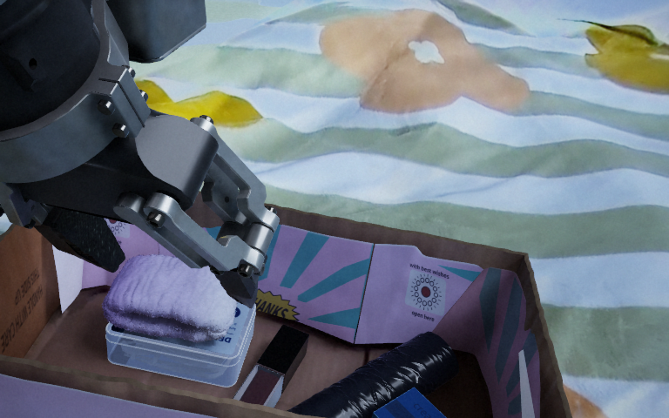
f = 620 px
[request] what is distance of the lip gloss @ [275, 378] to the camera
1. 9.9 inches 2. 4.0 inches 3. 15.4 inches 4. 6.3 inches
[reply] 3.
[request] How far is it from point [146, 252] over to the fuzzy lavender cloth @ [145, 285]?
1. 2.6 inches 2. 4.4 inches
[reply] 1.
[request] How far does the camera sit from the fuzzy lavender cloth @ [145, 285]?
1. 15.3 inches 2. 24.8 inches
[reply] 1.
